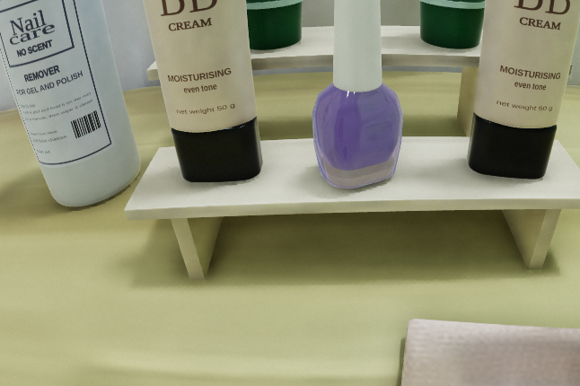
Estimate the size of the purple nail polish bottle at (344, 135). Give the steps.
Real size: about 3.2 cm
Edges: (313, 136), (402, 134)
Apparent size = sqrt((402 - 313)^2 + (136 - 134)^2) = 89 px
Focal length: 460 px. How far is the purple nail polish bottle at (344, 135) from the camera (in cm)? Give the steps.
Depth = focal length * real size / apparent size = 460 * 3.2 / 89 = 16.5 cm
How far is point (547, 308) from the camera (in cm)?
18.0
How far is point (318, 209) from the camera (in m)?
0.170
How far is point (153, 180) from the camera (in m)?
0.181
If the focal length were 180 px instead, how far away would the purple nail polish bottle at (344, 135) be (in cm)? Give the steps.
Depth = focal length * real size / apparent size = 180 * 3.2 / 89 = 6.5 cm
